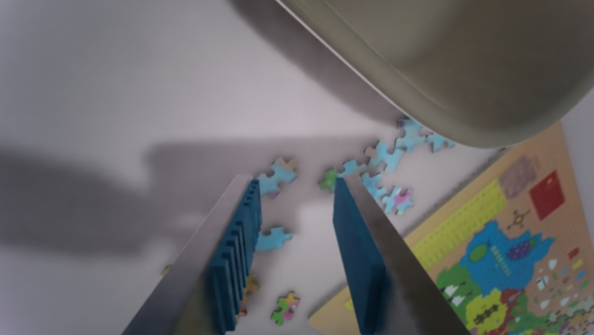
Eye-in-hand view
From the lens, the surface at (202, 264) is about 4.5 centimeters away.
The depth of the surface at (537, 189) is 22.2 centimeters.
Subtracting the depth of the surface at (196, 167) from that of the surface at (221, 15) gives -2.5 centimeters.
